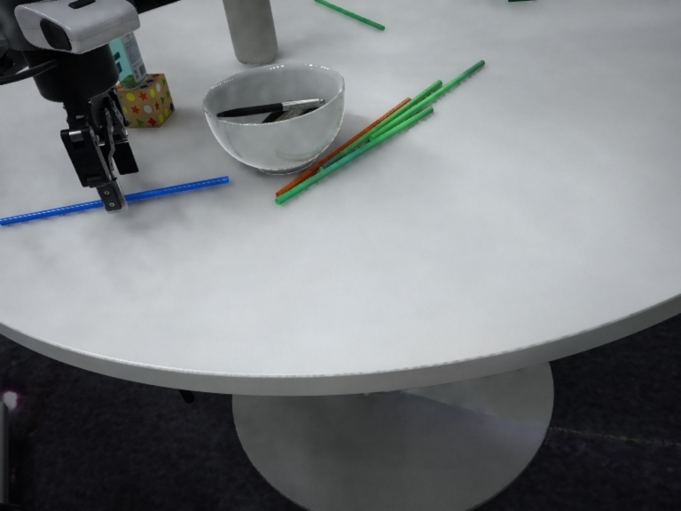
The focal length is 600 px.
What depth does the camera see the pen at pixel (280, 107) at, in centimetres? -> 64.8
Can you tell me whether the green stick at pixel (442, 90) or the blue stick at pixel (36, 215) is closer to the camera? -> blue stick
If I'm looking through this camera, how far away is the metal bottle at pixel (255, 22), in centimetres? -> 88.8
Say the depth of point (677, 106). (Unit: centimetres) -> 67.4
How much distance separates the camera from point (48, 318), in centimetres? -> 51.5
